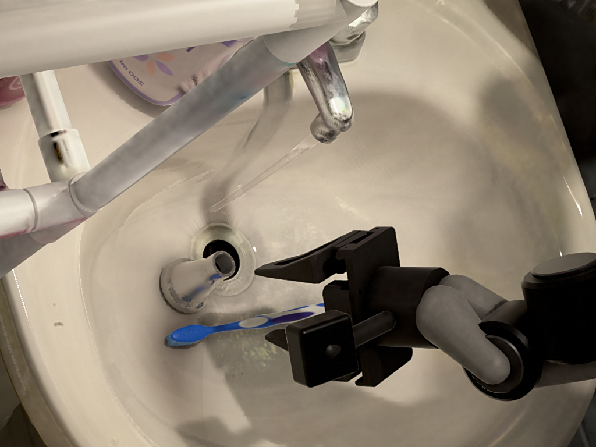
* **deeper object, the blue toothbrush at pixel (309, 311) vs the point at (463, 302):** blue toothbrush at pixel (309, 311)
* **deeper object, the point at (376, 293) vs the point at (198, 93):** point at (376, 293)
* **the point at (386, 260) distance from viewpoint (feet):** 4.2
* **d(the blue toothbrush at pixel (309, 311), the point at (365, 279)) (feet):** 0.6
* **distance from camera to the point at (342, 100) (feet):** 4.1
